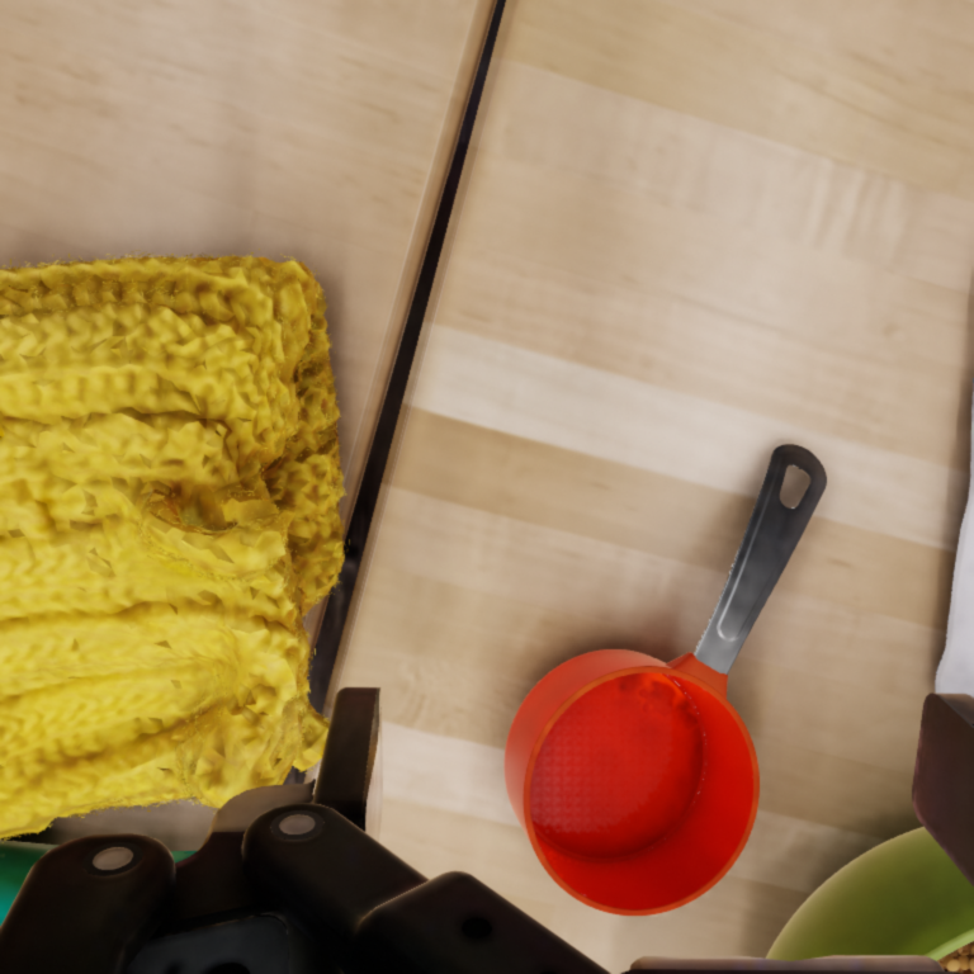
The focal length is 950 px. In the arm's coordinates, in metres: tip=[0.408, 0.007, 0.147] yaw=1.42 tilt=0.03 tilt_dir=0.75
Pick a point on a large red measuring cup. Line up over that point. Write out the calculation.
Large red measuring cup: pixel (614, 833)
Going straight down, the gripper lands at: (546, 513)
Gap right in the image: about 0.026 m
Gap up in the image: about -0.103 m
Image right, in the arm's axes = (cos(yaw), sin(yaw)) = (cos(1.42), sin(1.42)) = (0.150, 0.989)
Image up, in the arm's axes = (-sin(yaw), cos(yaw)) = (-0.989, 0.150)
Move = gap right * image right + gap up * image up = 0.026 * (0.150, 0.989) + (-0.103) * (-0.989, 0.150) = (0.106, 0.010) m
Goal = tip + move = (0.408, 0.007) + (0.106, 0.010) = (0.514, 0.017) m
Length of the move = sqrt(0.106^2 + 0.010^2) = 0.106 m
Lined up already (within 0.02 m)? 0.106 >= 0.02, so no
